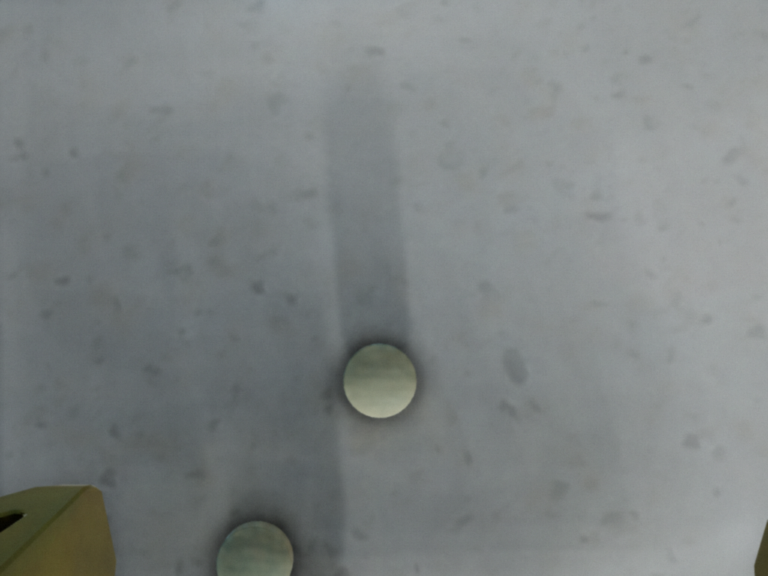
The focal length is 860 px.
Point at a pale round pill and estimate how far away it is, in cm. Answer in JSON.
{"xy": [386, 374], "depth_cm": 12.6}
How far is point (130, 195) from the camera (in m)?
0.13
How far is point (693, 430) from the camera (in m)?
0.13
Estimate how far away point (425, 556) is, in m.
0.13
